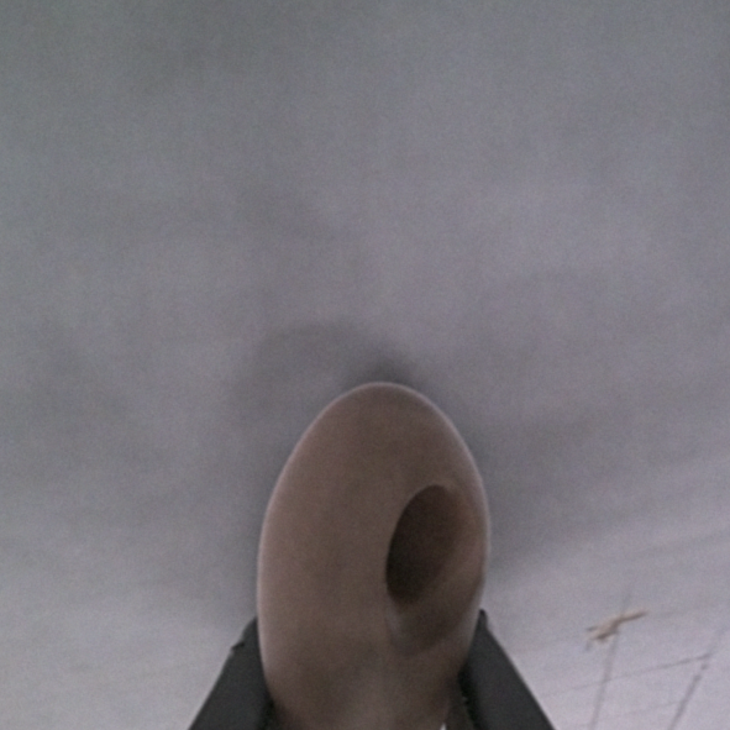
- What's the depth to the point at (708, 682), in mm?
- Its depth is about 155 mm.
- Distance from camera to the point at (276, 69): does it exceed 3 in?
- Nope
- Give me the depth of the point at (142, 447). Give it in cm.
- I'd estimate 7.2 cm.
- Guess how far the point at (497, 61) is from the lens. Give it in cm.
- 5.1 cm, roughly.
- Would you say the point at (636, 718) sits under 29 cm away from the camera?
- Yep
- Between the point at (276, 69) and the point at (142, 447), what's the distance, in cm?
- That's roughly 3.9 cm.
